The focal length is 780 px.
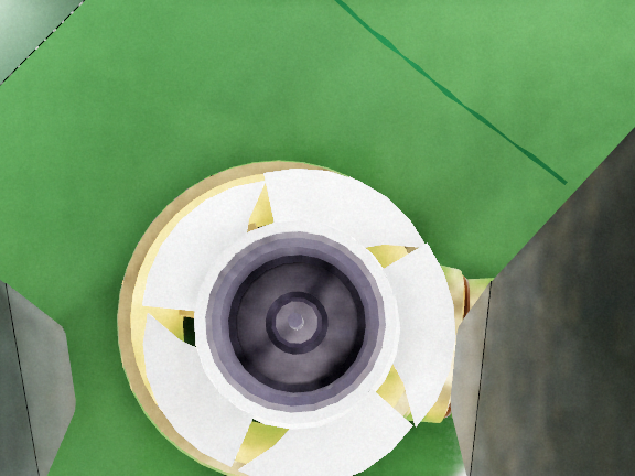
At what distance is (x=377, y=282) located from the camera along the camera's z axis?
98 millimetres

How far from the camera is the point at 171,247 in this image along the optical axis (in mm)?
105

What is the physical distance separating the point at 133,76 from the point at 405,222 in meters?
0.062

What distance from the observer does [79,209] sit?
5.50 inches

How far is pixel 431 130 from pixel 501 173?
0.015 m

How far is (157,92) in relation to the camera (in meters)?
0.143

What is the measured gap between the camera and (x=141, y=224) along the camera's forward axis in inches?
5.48

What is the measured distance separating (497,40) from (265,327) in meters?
0.074

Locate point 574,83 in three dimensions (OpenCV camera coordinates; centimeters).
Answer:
(4.7, -2.8, 14.3)

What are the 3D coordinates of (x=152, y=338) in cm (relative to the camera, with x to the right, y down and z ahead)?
(-2.3, 1.4, 11.1)

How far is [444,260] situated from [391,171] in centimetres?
1.8

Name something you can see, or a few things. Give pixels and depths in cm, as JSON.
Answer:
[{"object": "white fan impeller", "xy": [296, 366], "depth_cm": 10.3}]

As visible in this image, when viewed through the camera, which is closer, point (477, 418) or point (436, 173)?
point (477, 418)

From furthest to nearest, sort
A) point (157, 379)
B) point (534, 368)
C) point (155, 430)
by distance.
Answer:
point (155, 430) > point (157, 379) > point (534, 368)

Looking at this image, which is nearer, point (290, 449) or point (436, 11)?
point (290, 449)

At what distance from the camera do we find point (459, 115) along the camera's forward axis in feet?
0.466

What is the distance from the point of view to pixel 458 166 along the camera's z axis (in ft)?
0.461

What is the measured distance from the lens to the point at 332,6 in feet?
0.477
